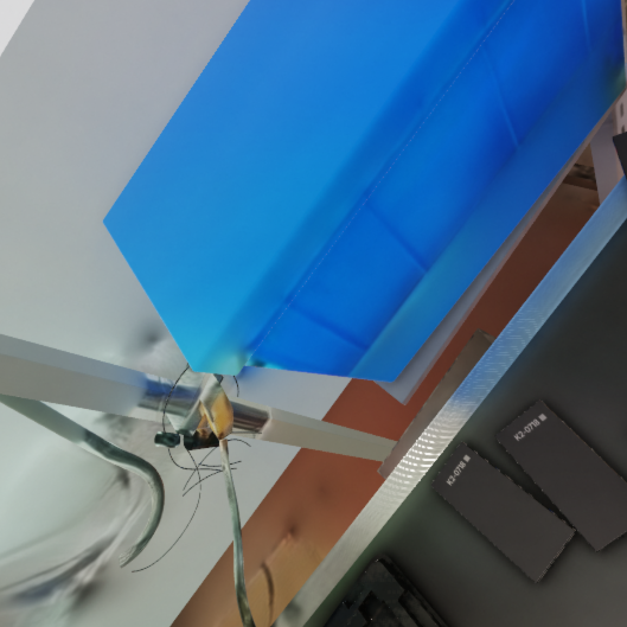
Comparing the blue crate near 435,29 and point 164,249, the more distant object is point 164,249.
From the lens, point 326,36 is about 43.1 cm away.
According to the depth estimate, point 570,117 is 53.1 cm from the camera.
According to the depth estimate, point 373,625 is 34.3 cm from the camera.
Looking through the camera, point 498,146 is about 47.7 cm away.
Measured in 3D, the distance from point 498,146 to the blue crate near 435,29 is 18.0 cm.
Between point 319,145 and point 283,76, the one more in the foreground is point 319,145.
